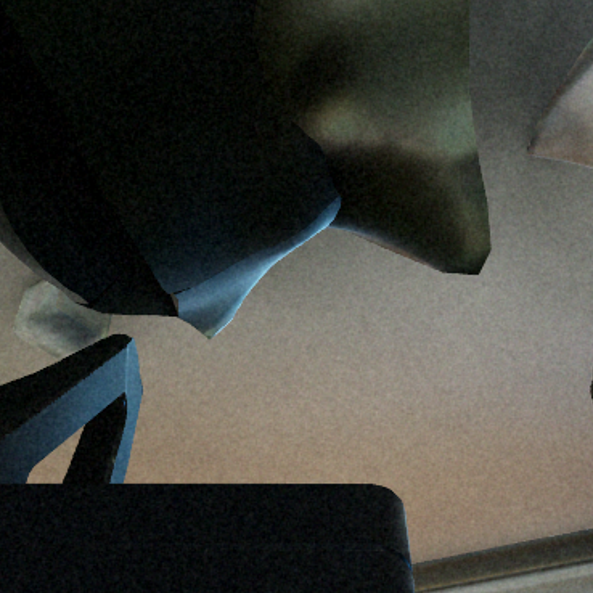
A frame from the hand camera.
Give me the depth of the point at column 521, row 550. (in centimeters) 78.6 centimeters.
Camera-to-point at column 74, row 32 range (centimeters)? 25.1 centimeters.
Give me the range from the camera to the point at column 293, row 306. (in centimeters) 53.1 centimeters.
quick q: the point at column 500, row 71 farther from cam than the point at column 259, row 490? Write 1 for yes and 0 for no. 1
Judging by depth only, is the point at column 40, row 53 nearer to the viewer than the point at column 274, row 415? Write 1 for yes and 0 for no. 1
